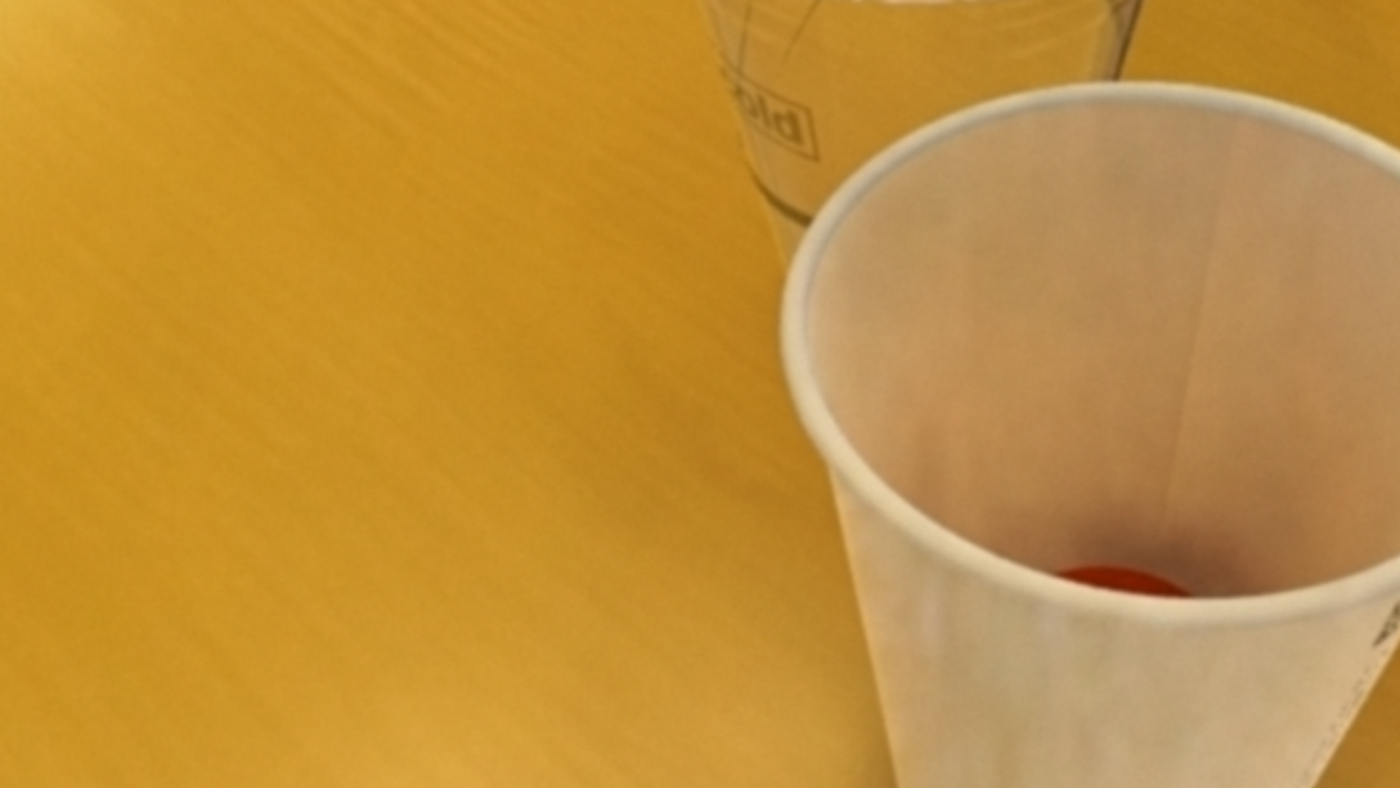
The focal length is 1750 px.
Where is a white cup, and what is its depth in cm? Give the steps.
Location: (1242, 326)
Endpoints: (892, 763), (1327, 119)
Apparent size = √((1327 − 892)² + (763 − 119)²) = 777 px
Real size ≈ 10.3 cm
Distance from the camera = focal length × real size ÷ apparent size = 1750 × 10.3 ÷ 777 = 23.2 cm
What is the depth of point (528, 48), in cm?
42.8
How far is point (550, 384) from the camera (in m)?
0.349
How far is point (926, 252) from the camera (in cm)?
23.7
